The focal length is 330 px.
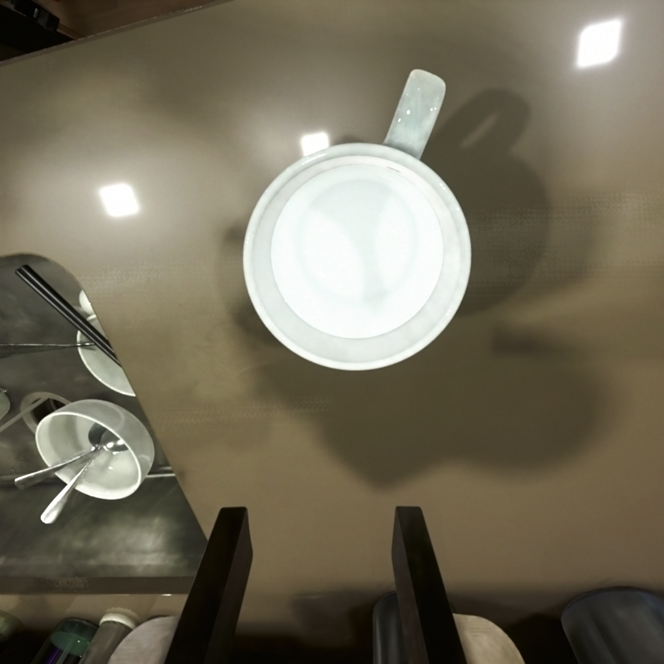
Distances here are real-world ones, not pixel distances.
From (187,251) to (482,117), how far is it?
7.14 inches

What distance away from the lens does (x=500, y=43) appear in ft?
0.497

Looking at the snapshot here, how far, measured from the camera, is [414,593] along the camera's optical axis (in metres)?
0.071

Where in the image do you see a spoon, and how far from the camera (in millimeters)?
(28, 479), 490 millimeters

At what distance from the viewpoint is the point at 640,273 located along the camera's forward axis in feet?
0.618

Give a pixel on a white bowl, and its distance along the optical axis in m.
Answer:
[92, 427], 0.473 m

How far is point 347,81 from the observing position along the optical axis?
0.533 feet

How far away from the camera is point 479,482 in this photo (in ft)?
0.873

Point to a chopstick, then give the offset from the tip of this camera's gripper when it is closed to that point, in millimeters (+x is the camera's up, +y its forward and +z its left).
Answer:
(52,303), offset (89, 249, 294)

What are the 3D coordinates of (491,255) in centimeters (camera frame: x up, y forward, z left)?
(4.5, 19.1, -9.4)

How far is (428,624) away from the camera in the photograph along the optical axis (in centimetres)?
6.5

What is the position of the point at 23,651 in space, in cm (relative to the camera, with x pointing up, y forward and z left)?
(-47.3, 48.4, 45.7)

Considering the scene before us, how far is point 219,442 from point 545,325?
25.7 cm

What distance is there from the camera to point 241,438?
0.881 ft

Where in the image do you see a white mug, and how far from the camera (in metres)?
[373,290], 0.158 metres

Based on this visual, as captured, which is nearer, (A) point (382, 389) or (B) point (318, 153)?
(B) point (318, 153)

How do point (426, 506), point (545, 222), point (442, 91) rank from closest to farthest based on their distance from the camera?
point (442, 91), point (545, 222), point (426, 506)

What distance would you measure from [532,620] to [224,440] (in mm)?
372

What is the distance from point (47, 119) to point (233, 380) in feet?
0.614

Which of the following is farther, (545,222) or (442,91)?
(545,222)

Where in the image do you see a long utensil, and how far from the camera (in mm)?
[14,352], 343 mm

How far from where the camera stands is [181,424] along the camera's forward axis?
0.268 m
